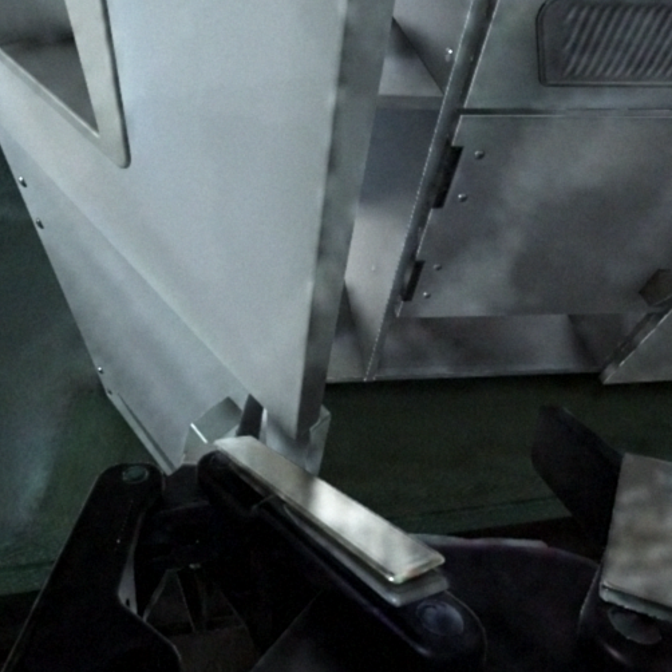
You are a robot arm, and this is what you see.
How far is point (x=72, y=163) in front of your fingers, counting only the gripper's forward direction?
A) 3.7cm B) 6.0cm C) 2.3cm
C) 2.3cm

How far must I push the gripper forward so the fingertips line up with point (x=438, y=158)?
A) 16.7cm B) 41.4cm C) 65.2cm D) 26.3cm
A) 16.7cm

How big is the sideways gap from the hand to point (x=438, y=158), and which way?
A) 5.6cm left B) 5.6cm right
B) 5.6cm right

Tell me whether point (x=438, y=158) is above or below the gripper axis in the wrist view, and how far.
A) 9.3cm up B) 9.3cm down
A) 9.3cm up

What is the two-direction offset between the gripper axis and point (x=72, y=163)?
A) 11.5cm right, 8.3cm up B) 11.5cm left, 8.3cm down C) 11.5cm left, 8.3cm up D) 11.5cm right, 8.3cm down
C) 11.5cm left, 8.3cm up

